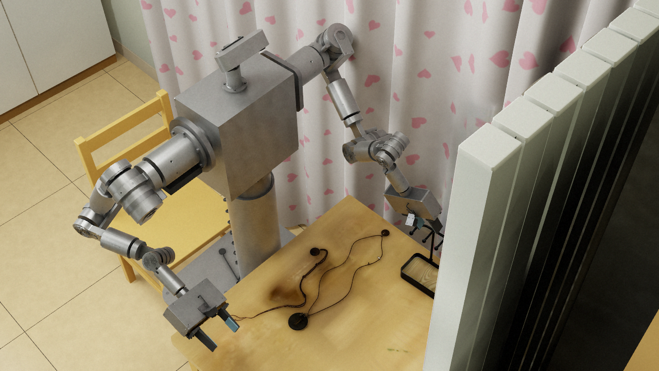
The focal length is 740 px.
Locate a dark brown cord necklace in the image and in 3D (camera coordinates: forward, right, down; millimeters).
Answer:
[315,251], at (2432, -46, 217)

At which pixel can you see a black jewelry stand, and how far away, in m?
(416, 265), 2.379 m

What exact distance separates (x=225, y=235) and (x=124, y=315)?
64.1cm

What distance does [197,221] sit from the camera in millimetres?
2936

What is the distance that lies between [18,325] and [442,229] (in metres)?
1.854

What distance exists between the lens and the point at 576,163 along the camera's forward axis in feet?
4.275

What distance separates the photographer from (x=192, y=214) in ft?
9.715

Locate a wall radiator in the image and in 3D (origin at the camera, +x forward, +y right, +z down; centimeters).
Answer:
[524, 211], at (122.4, 32.1, 4.2)

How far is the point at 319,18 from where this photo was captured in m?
2.408

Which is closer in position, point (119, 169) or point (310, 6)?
point (119, 169)

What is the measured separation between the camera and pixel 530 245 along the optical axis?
138.3cm

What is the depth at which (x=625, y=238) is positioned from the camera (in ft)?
7.287

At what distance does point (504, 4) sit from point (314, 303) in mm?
1069

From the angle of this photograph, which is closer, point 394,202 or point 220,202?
point 394,202

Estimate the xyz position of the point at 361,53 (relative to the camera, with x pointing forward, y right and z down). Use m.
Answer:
(2.302, 0.098, -0.409)

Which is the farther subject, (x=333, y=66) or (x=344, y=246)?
(x=344, y=246)

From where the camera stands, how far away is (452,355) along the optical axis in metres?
1.383

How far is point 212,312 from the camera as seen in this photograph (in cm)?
194.1

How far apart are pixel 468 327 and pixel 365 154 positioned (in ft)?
2.751

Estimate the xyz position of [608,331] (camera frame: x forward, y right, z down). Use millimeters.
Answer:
(2513, 944, 492)
